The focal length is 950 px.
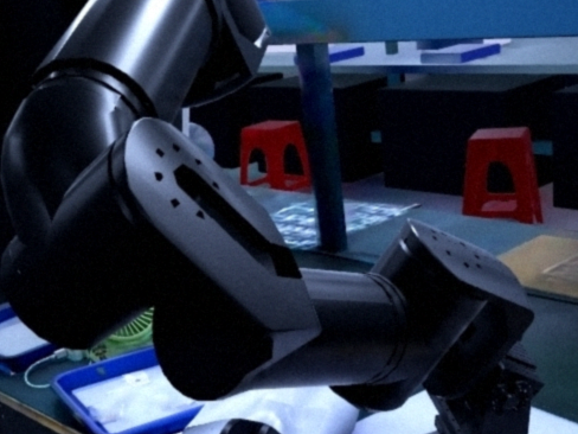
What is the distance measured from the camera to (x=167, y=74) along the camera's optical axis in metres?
0.569

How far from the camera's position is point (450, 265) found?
62.7 cm

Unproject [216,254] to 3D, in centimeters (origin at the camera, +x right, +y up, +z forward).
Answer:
(-3.5, -1.8, 45.4)

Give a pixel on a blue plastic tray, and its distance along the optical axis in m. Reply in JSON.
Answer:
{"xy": [69, 383], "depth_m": 1.426}

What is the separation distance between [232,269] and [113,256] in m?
0.058

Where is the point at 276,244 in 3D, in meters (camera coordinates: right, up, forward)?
(-0.007, -0.015, 0.493)

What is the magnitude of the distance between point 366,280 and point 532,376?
159mm

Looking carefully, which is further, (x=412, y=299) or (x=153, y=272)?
(x=412, y=299)

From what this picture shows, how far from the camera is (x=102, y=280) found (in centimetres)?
46.1

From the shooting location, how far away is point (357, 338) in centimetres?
58.2

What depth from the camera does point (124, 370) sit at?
1469mm

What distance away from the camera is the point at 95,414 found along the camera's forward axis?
51.46 inches

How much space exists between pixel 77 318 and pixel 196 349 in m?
0.079

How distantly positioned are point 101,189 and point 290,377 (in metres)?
0.175

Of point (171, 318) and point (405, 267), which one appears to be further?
point (405, 267)

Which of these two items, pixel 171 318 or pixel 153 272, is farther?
pixel 171 318

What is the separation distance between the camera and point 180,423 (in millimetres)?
1280

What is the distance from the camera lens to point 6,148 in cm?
50.4
